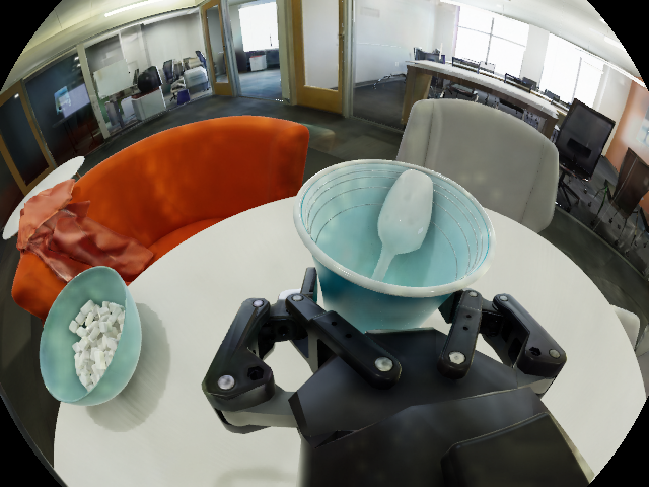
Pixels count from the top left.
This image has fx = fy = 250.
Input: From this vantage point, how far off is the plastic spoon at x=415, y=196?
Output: About 5 inches.
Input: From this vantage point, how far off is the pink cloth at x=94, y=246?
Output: About 20 inches.
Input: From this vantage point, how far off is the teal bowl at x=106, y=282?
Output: About 9 inches.
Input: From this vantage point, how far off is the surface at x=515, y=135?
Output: About 22 inches.
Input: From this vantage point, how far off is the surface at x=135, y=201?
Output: About 26 inches.
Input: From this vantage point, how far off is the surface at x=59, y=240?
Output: About 15 inches.
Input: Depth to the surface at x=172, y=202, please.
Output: About 30 inches.
